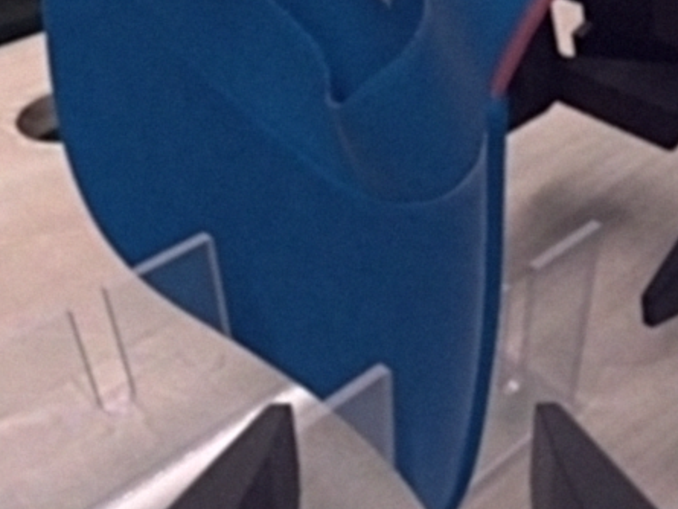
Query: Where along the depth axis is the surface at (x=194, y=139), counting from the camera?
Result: ~232 mm
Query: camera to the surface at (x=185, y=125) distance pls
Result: ~232 mm
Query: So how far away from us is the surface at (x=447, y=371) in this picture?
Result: ~172 mm
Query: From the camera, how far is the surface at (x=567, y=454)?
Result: ~93 mm
